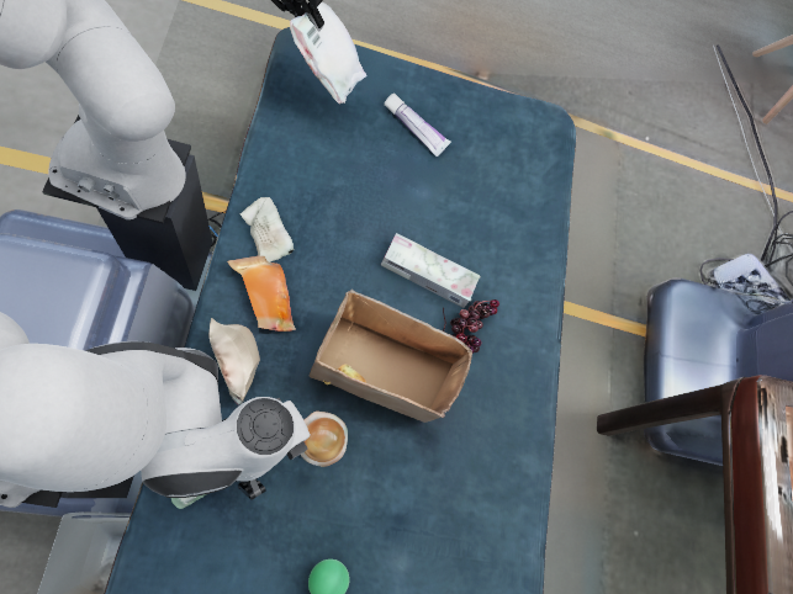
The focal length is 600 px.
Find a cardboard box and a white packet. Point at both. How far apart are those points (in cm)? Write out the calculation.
Cardboard box: pixel (422, 366), depth ≈ 115.9 cm
White packet: pixel (269, 235), depth ≈ 114.0 cm
Difference in the image plane ≈ 38.3 cm
Depth difference = 115.9 − 114.0 = 1.9 cm
Straight-line distance = √(difference in the image plane² + depth difference²) = √(38.3² + 1.9²) = 38.3 cm
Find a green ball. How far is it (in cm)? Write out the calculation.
Location: (323, 584)
Opposite edges: (308, 581), (348, 581)
Size in pixels = 348 − 308 = 40 px
Actual size ≈ 6.3 cm
Distance from the camera = focal length × actual size / size in pixels = 600 × 6.3 / 40 = 94.5 cm
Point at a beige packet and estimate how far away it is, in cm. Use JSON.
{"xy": [239, 351], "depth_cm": 100.0}
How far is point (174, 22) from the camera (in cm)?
208.3
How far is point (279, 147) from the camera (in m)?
1.227
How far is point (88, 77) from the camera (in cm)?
76.9
